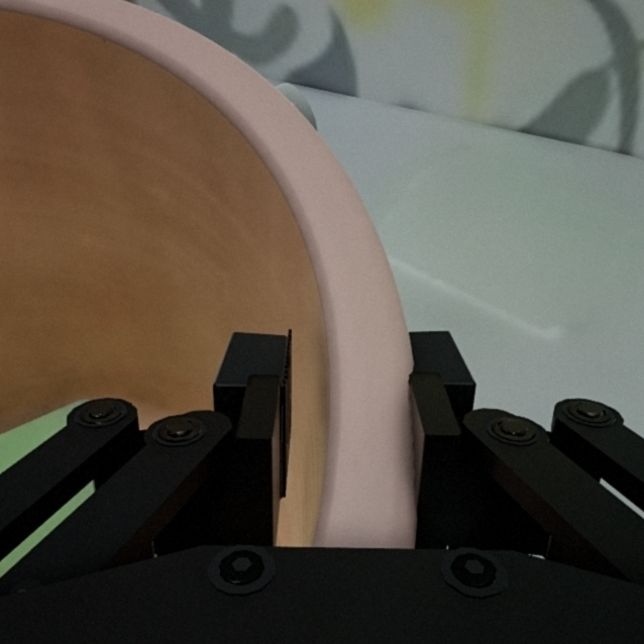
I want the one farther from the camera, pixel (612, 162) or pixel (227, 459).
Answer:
Pixel (612, 162)
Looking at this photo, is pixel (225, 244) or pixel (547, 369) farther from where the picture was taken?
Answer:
Pixel (547, 369)
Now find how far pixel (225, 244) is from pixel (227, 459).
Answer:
3.0 inches
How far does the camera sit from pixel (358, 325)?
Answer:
3.3 inches
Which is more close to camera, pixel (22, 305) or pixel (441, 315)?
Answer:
Pixel (22, 305)
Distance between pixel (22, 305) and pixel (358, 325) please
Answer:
6.1 inches
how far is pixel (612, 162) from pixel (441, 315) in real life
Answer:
6.2 inches
